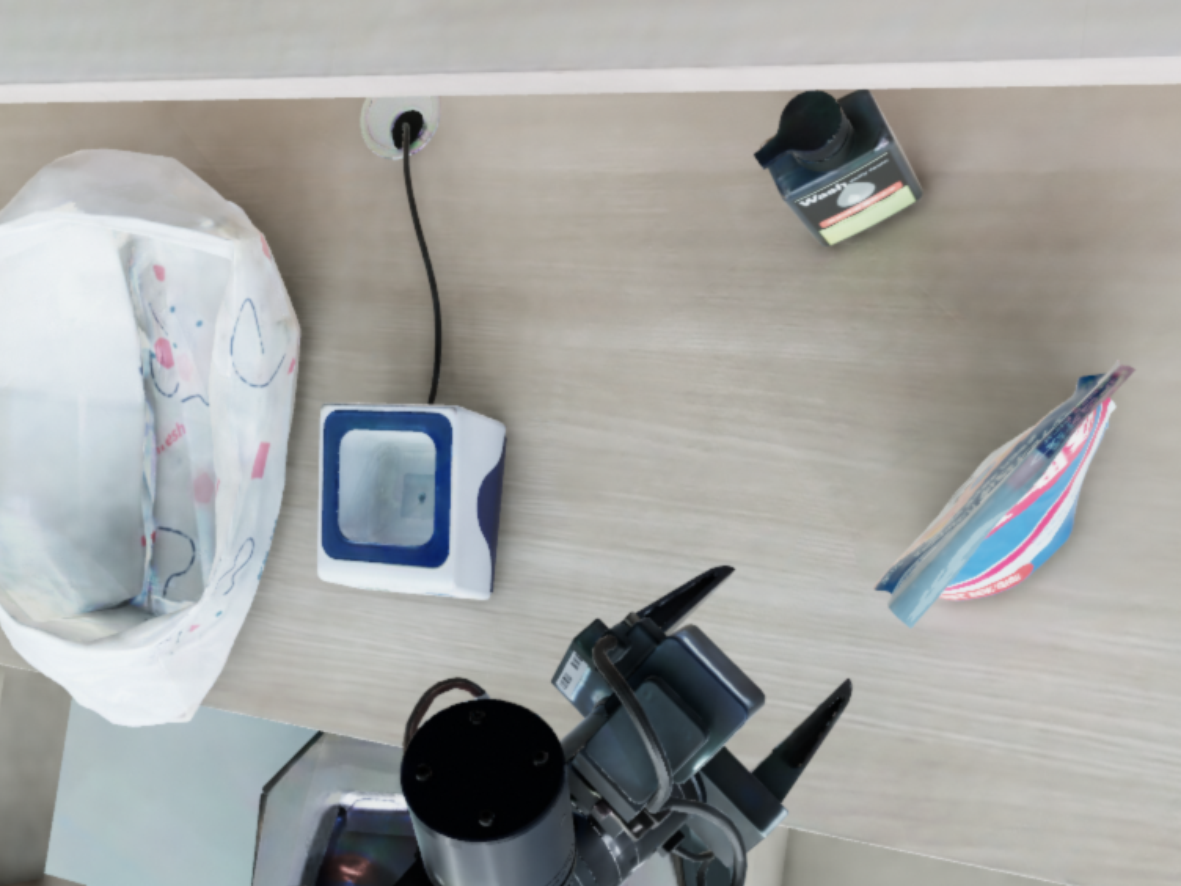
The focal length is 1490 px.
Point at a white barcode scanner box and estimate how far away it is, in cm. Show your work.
Pixel: (388, 498)
Opposite edges: (399, 592), (415, 403)
Size in pixels = √((415 − 399)² + (592 − 403)²) = 190 px
True size ≈ 11.1 cm
Depth = focal length × true size / size in pixels = 1490 × 11.1 / 190 = 87.0 cm
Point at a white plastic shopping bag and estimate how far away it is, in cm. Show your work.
Pixel: (79, 440)
Opposite edges: (80, 705), (149, 154)
Size in pixels = √((149 − 80)² + (705 − 154)²) = 555 px
True size ≈ 35.6 cm
Depth = focal length × true size / size in pixels = 1490 × 35.6 / 555 = 95.6 cm
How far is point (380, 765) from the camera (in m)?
1.498
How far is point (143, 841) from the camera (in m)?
1.892
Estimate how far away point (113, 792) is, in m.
1.920
